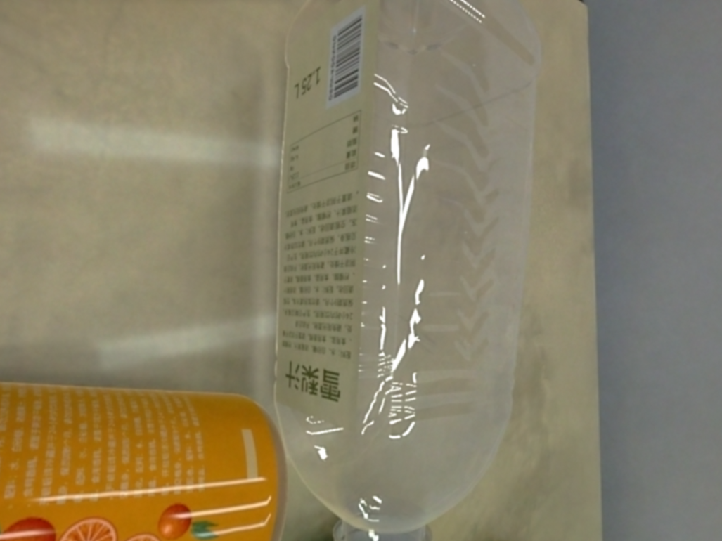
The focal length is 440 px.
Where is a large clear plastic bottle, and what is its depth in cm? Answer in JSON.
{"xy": [412, 223], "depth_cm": 13.1}
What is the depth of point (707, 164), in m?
0.371
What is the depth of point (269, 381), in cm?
18.9
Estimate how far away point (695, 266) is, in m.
0.391
